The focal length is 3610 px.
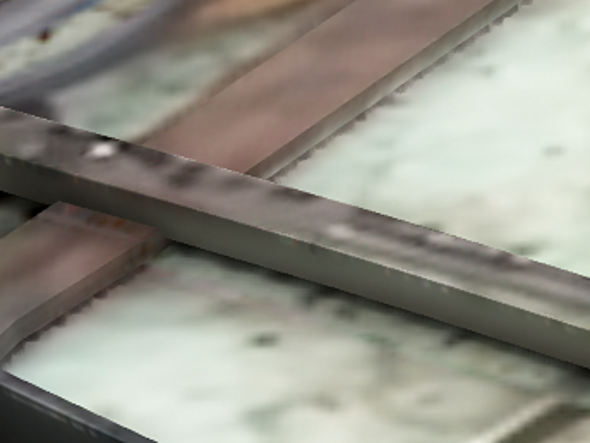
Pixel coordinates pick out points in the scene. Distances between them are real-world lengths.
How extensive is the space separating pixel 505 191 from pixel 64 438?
0.258 ft

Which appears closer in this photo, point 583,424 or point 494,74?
point 583,424

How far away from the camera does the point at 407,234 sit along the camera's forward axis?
0.456 meters

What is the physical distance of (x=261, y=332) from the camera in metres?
0.459

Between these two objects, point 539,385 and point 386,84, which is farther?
point 386,84

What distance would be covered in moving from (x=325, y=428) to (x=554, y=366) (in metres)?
0.030

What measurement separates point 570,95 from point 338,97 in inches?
1.23

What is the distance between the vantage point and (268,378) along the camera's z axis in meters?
0.452

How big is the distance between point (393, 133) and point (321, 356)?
4.4 centimetres

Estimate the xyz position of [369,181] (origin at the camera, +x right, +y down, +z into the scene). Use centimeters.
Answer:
(1.0, -0.5, 47.9)

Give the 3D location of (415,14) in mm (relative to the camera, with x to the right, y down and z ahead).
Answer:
(17, -29, 499)

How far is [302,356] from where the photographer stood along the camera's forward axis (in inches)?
17.89

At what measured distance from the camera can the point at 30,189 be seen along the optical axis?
47.9cm

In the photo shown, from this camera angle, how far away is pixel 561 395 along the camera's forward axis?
44.3cm

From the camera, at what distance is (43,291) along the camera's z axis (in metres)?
0.464

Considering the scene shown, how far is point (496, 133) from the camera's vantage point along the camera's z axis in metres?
0.483
